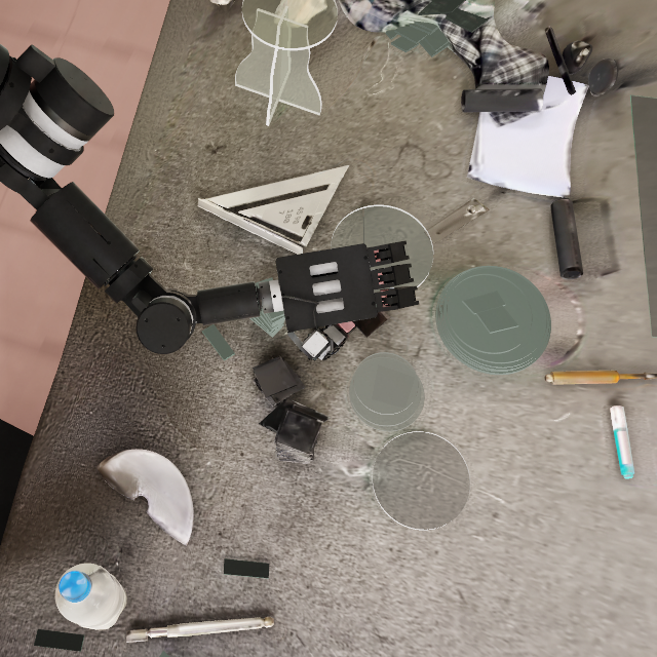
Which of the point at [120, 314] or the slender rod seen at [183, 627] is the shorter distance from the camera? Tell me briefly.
The slender rod seen at [183, 627] is closer to the camera.

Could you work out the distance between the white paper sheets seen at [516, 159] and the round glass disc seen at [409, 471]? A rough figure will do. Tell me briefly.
Straight line: 0.6m.

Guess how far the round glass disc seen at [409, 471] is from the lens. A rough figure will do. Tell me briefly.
It's about 1.3m away.

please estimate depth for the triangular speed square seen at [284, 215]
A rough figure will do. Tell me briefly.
The triangular speed square seen at [284, 215] sits about 1.4m away.

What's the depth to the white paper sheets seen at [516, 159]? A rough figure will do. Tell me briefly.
Its depth is about 1.5m.

